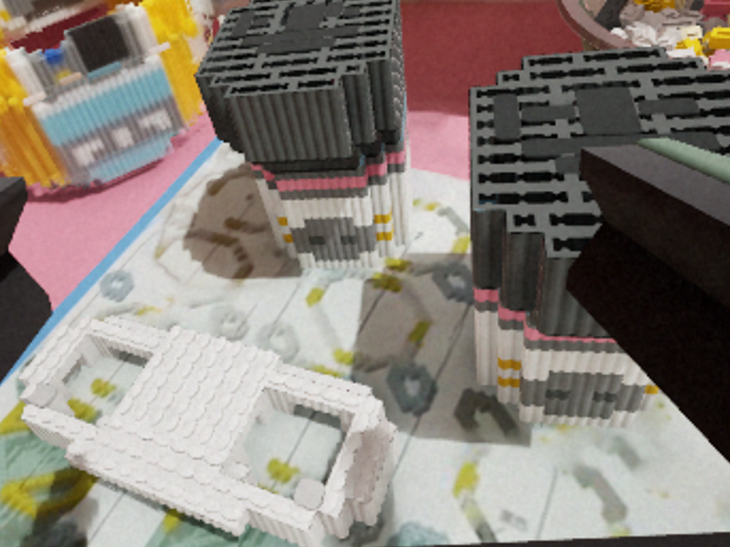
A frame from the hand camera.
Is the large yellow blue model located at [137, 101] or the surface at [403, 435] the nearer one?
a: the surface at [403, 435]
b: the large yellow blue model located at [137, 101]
a: the surface at [403, 435]
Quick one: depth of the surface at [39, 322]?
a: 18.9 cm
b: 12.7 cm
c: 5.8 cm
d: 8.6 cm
d: 8.6 cm
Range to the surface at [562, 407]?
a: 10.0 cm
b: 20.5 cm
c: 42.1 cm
b: 20.5 cm
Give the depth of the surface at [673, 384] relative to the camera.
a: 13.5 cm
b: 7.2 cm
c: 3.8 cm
b: 7.2 cm
